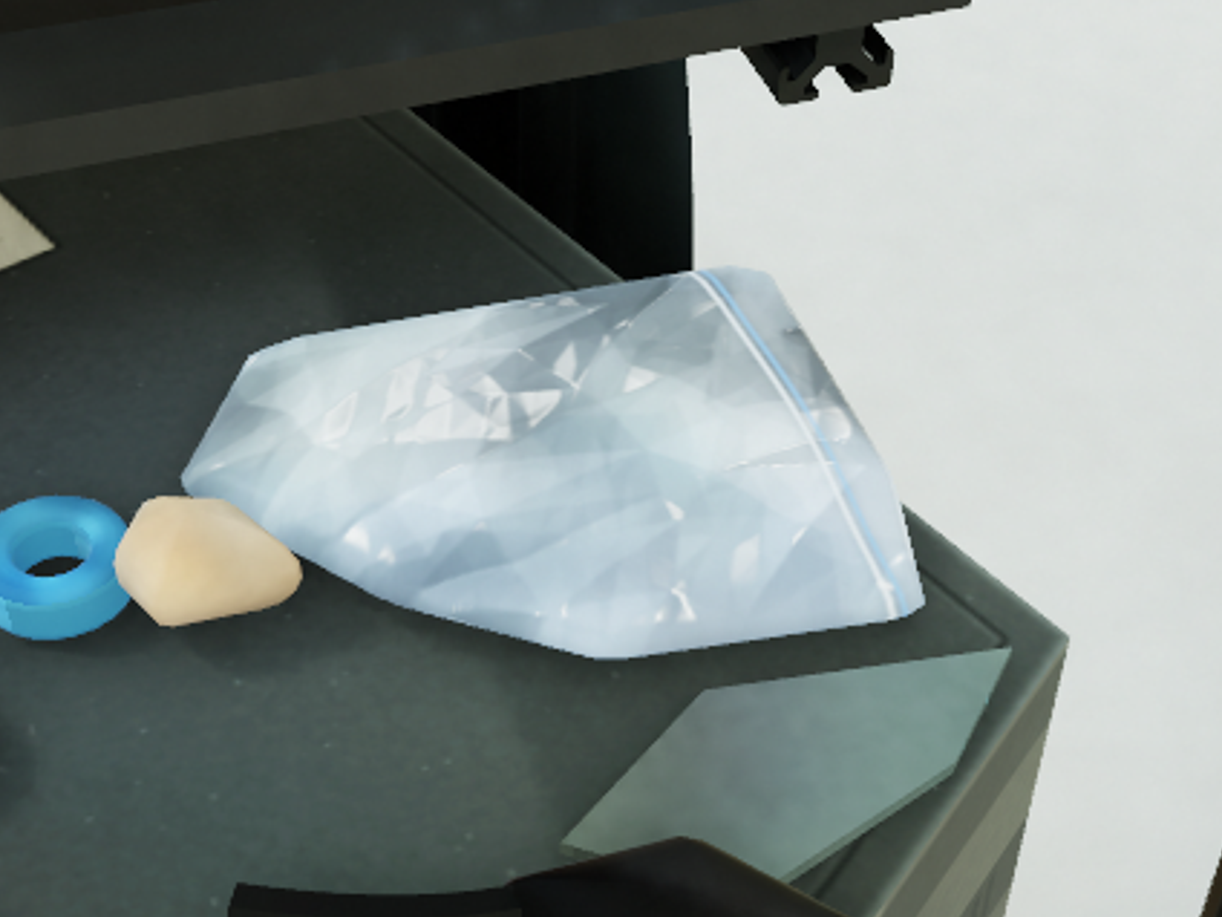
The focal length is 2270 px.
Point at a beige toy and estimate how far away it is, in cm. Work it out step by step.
Location: (154, 563)
Edge pixels: (115, 571), (279, 540)
Span in pixels = √((279 - 115)² + (571 - 540)²) = 167 px
Actual span ≈ 3.4 cm
Depth = focal length · actual span / span in pixels = 2270 · 3.4 / 167 = 46.2 cm
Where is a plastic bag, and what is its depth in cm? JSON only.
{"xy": [713, 422], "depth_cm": 52.3}
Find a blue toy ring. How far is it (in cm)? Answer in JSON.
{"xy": [41, 534], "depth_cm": 49.6}
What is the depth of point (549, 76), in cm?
32.4
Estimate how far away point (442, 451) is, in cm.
50.7
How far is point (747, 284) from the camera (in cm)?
56.6
